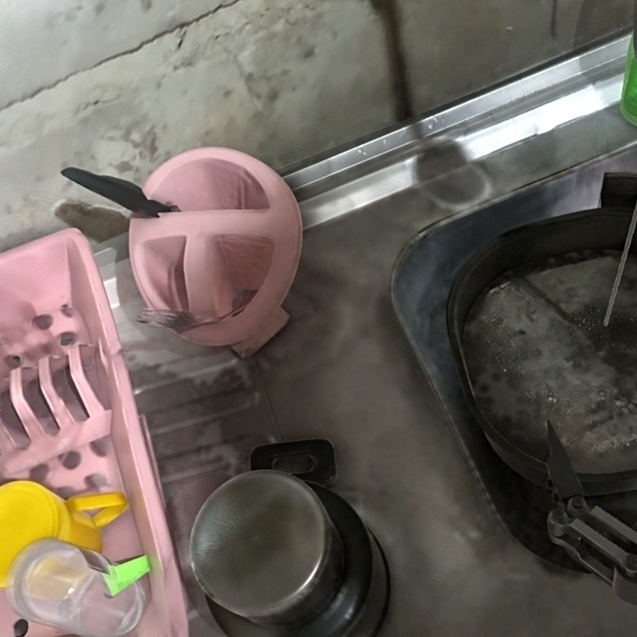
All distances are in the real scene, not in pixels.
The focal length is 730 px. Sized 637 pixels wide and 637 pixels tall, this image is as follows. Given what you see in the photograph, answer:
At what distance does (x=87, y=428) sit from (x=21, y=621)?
0.546 ft

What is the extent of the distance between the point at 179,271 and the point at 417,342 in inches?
10.05

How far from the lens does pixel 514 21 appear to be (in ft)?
2.25

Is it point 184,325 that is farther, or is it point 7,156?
point 7,156

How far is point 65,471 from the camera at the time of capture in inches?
24.89

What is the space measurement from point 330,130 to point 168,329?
0.830 feet

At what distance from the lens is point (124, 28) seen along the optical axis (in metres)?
0.57

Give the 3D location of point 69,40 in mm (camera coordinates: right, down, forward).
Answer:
(-194, -217, 561)

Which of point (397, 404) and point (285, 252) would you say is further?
point (397, 404)

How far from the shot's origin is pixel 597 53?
734 mm

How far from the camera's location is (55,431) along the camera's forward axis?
0.65m

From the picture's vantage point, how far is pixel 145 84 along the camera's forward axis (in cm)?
61.3

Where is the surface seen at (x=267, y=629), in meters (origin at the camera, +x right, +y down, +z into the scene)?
(-0.034, 0.204, 0.474)

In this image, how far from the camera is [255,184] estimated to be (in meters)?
0.60

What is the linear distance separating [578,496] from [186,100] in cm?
45.2

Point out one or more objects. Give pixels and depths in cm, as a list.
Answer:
- clear cup (61, 593): 46.7 cm
- black cookware (324, 596): 46.2 cm
- steel fork (184, 321): 56.1 cm
- black utensil (95, 182): 58.1 cm

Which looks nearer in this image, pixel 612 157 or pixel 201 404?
pixel 201 404

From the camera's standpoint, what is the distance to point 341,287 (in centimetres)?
69.4
